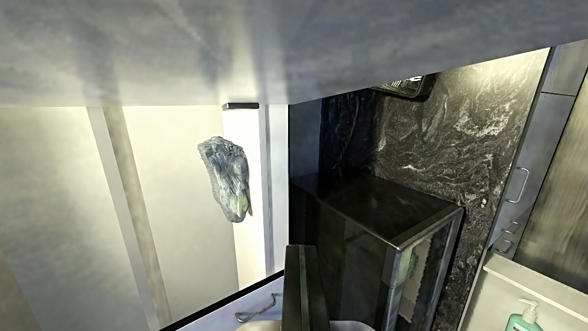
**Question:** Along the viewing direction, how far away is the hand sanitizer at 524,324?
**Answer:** It's 25.2 in away.

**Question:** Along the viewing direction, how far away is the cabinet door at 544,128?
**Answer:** It's 27.5 in away.

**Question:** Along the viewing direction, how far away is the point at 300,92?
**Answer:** It's 11.9 in away.

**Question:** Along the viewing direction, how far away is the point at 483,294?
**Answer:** It's 29.6 in away.

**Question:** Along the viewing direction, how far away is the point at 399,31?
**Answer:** It's 4.4 in away.

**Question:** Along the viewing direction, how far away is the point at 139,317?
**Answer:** It's 27.0 in away.

